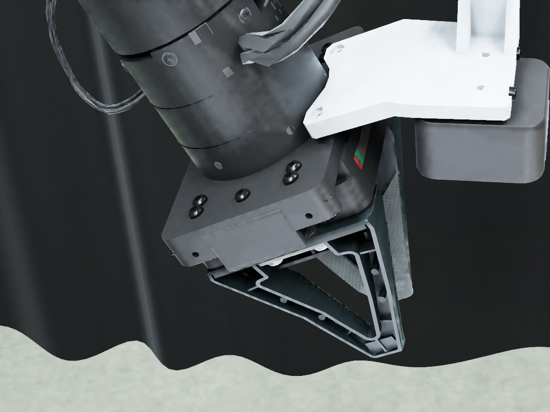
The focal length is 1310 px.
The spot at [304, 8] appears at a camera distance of 384mm.
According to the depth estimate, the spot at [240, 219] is 432mm from the camera.
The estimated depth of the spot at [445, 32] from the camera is 448mm.
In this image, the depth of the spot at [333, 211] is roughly 424mm.
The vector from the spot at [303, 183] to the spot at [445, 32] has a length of 75mm.
